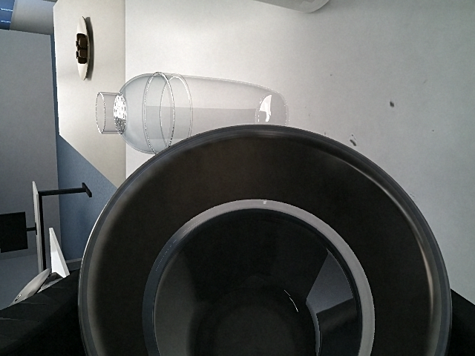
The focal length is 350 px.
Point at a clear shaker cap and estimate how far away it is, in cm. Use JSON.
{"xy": [133, 113], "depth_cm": 32.5}
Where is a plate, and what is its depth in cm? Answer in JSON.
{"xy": [81, 22], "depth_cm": 136.1}
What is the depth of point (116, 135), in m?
1.102
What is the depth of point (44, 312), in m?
0.077
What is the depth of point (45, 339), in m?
0.070
